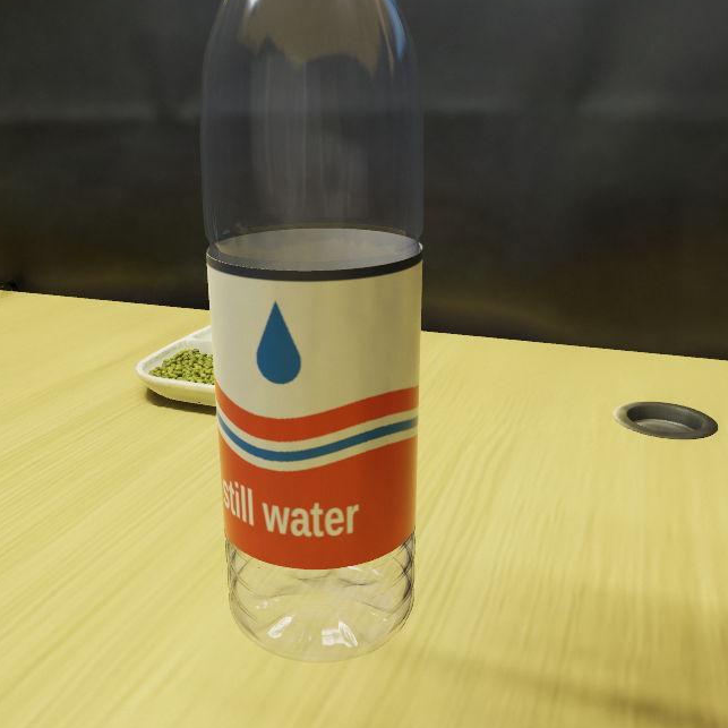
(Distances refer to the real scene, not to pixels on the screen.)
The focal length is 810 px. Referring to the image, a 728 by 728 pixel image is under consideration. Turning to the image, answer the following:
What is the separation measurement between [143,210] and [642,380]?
47.7 cm

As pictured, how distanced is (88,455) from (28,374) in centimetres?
16.5

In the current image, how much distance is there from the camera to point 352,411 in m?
0.219

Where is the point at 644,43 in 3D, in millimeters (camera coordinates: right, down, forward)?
(195, -223, 575)

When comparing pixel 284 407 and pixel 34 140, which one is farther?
pixel 34 140

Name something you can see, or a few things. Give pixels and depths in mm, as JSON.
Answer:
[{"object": "clear water bottle", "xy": [342, 168], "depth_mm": 197}]

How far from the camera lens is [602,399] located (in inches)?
21.57

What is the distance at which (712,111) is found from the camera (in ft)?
1.897

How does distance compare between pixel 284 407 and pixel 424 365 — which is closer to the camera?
pixel 284 407

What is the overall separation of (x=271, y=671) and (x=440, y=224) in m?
0.466

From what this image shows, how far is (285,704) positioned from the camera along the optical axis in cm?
26.9

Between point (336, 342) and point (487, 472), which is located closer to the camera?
point (336, 342)

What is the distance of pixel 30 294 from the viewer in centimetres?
81.7

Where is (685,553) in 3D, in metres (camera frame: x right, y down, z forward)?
(0.142, 0.084, 0.364)

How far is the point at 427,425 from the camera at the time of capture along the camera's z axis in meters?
0.501

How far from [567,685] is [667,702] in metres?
0.032

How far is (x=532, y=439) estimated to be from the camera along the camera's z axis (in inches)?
18.95

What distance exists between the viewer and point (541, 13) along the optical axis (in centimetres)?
59.7
